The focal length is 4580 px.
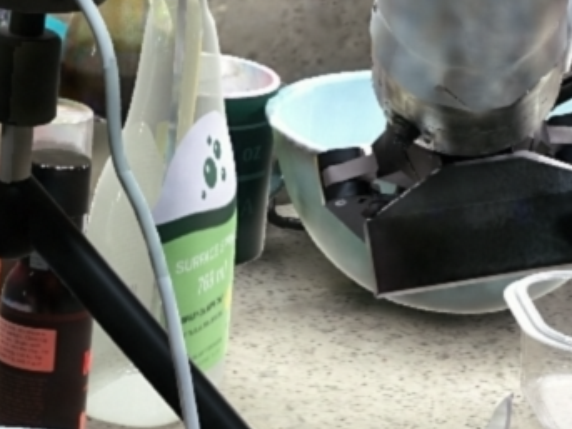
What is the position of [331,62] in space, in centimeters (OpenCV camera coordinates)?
(2.7, -9.0, 270.9)

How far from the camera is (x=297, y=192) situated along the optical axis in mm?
2532

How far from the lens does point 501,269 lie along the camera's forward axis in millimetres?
2062

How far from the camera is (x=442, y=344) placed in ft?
8.189

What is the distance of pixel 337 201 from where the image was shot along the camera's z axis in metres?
2.167

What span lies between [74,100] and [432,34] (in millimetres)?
471

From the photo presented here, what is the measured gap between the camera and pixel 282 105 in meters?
2.588

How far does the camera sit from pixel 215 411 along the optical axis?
1.522 metres

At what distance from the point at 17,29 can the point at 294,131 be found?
1.084 meters

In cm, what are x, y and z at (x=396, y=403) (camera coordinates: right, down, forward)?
(5.8, 9.9, 239.7)

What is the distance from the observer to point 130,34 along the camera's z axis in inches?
94.96

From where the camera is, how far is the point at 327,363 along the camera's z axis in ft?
8.035

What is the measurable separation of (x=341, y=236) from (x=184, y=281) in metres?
0.229

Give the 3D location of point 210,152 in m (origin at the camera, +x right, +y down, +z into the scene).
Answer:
(-0.038, -0.031, 2.314)

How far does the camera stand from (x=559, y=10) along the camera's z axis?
2.003 m

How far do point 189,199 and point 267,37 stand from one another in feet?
1.294
